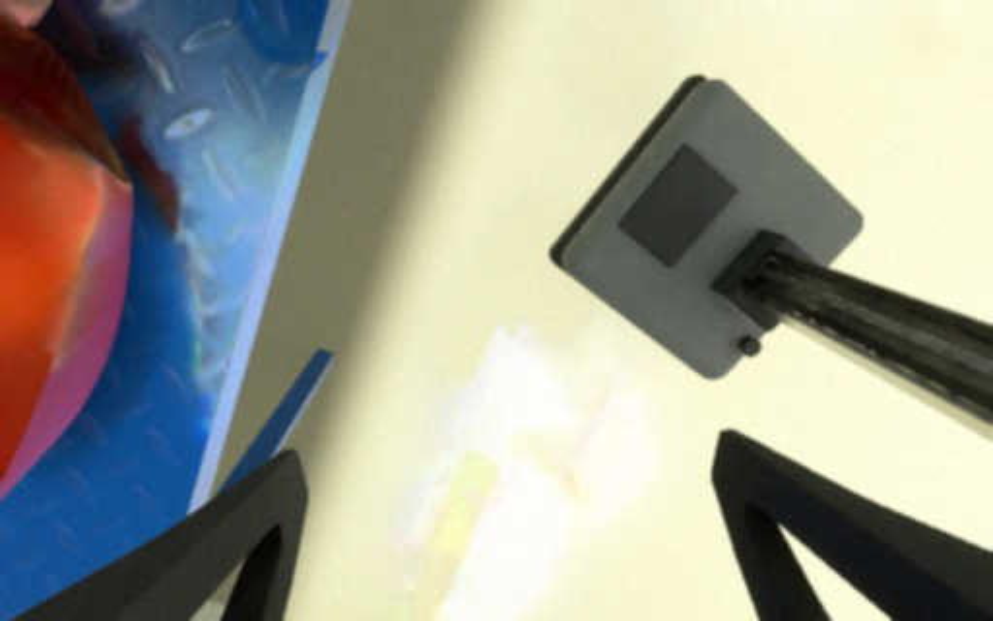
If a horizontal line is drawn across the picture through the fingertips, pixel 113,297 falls above it.
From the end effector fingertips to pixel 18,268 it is 8 inches.
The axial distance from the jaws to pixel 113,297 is 7 inches.
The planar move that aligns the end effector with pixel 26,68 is 7 inches left and 3 inches up.
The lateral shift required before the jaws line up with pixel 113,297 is 8 inches left.
